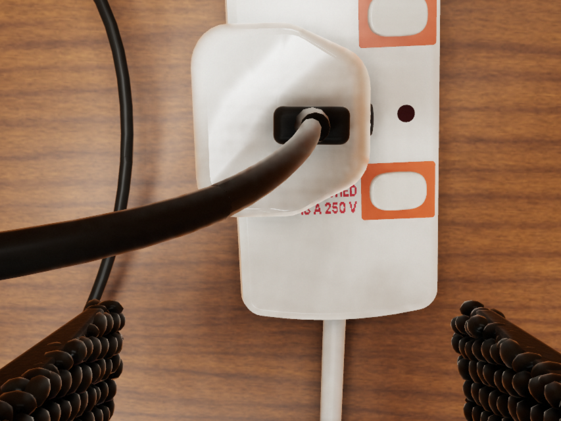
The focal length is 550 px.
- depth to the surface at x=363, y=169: 14.8 cm
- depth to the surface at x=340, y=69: 13.6 cm
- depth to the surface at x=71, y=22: 18.9 cm
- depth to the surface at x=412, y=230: 17.4 cm
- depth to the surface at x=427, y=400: 21.6 cm
